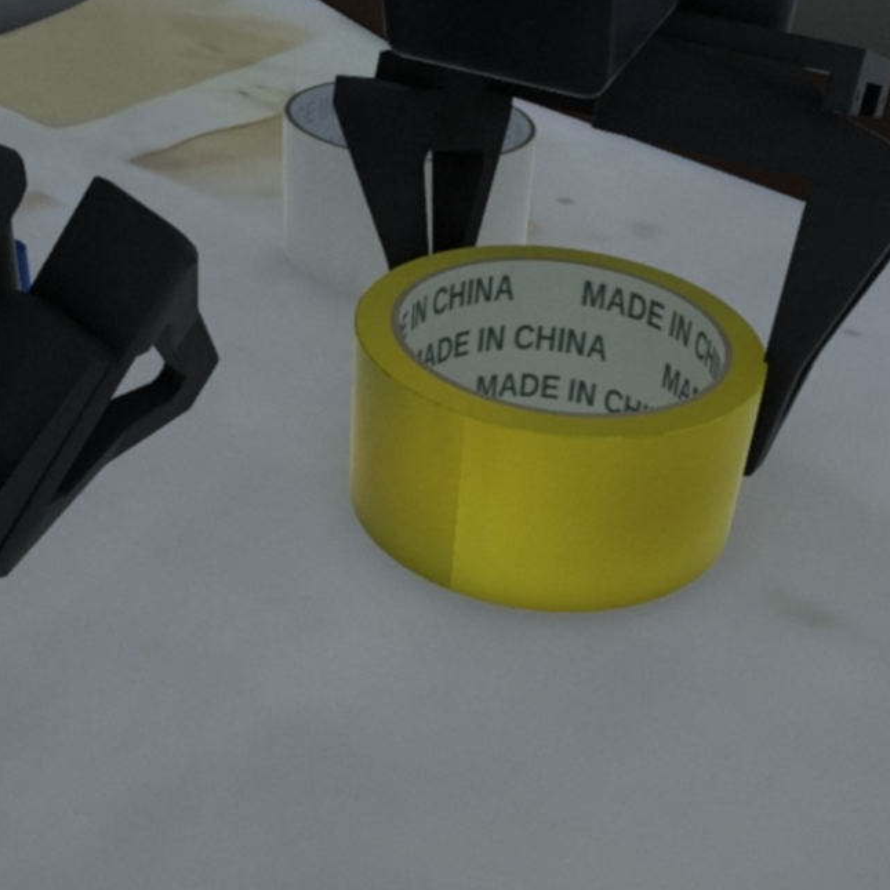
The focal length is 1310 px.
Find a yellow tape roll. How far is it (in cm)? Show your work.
Position in the image: (480, 406)
Opposite edges: (351, 419), (750, 438)
Size in pixels = sqrt((750 - 351)^2 + (438 - 419)^2) = 399 px
Physical size ≈ 8.9 cm
Distance = focal length * physical size / size in pixels = 1310 * 8.9 / 399 = 29.2 cm
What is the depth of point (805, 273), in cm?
28.5
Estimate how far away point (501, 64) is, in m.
0.220
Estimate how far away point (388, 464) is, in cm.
28.9
